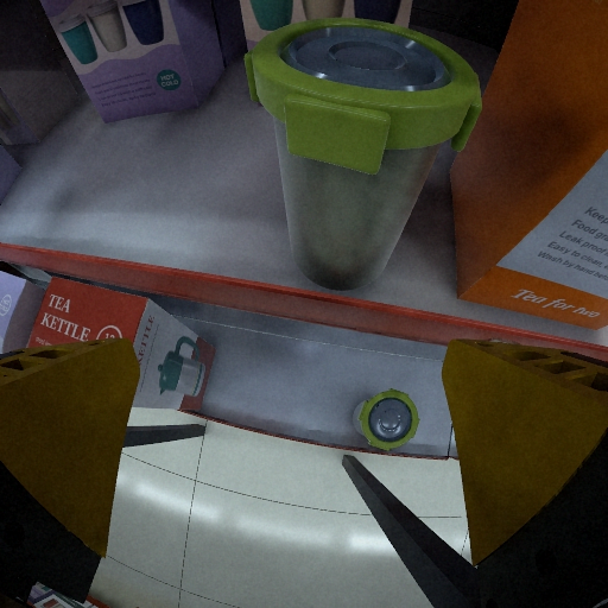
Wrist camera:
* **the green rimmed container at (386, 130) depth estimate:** 2.4 inches.
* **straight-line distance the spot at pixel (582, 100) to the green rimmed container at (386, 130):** 3.2 inches.
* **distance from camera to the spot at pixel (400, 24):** 5.8 inches.
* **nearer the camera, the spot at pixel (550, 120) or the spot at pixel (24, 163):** The spot at pixel (550, 120).
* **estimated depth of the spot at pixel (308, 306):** 7.0 inches.
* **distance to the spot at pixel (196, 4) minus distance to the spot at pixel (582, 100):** 4.5 inches.
